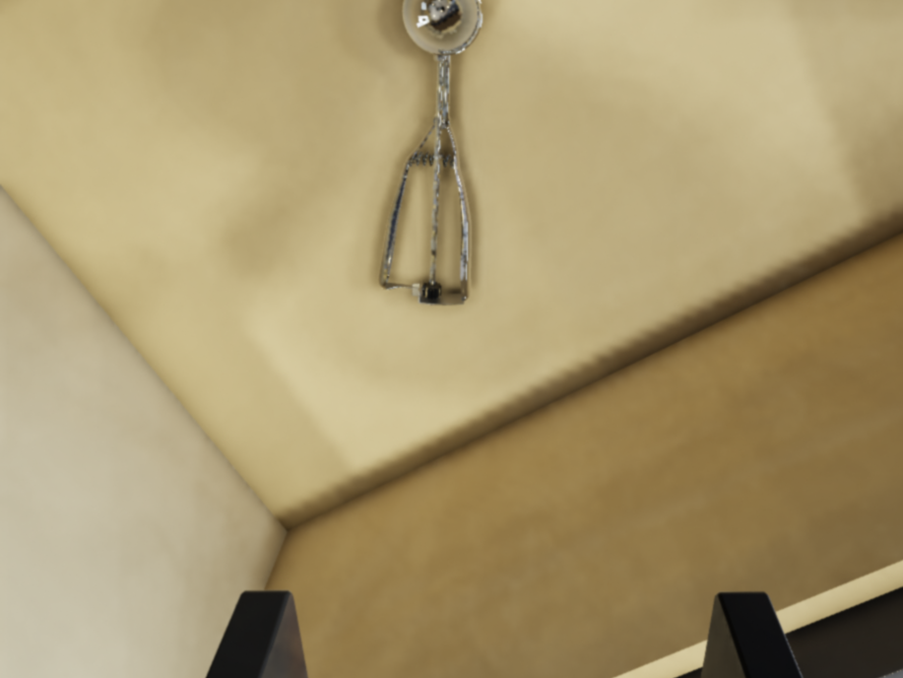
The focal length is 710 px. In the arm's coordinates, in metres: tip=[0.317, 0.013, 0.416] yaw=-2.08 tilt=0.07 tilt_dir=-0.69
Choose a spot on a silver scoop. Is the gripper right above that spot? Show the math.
Silver scoop: at (453, 25)
Going straight down, the gripper lands at: (496, 163)
Offset right in the picture ≈ -0.025 m
Offset up in the picture ≈ 0.083 m
Picture right, in the arm's axes = (cos(yaw), sin(yaw)) = (cos(-2.08), sin(-2.08)) = (-0.487, -0.873)
Picture up, in the arm's axes = (-sin(yaw), cos(yaw)) = (0.873, -0.487)
Move = offset right * picture right + offset up * picture up = -0.025 * (-0.487, -0.873) + 0.083 * (0.873, -0.487) = (0.085, -0.019) m
Goal = tip + move = (0.317, 0.013) + (0.085, -0.019) = (0.402, -0.006) m
Length of the move = sqrt(0.085^2 + (-0.019)^2) = 0.087 m
Lined up (within 0.02 m)? 0.087 >= 0.02, so no
